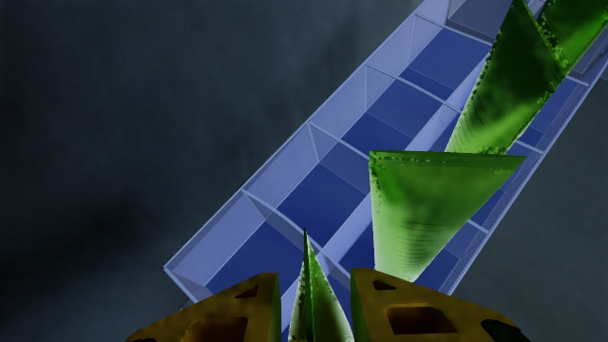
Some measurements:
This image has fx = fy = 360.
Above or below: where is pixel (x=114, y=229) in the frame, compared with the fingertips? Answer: Above
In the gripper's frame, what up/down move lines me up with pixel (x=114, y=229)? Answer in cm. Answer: 2.9 cm down
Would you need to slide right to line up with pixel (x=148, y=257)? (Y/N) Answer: N
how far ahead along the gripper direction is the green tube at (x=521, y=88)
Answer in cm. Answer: About 6.6 cm
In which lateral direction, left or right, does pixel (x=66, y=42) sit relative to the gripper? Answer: Left
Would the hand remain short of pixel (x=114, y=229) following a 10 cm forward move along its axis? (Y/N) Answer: N
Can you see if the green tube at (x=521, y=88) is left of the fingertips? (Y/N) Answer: N
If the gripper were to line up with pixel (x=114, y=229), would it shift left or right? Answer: Left
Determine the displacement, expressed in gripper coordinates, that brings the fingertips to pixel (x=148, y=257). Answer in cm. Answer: 8.3 cm left, 6.2 cm down, 7.4 cm forward
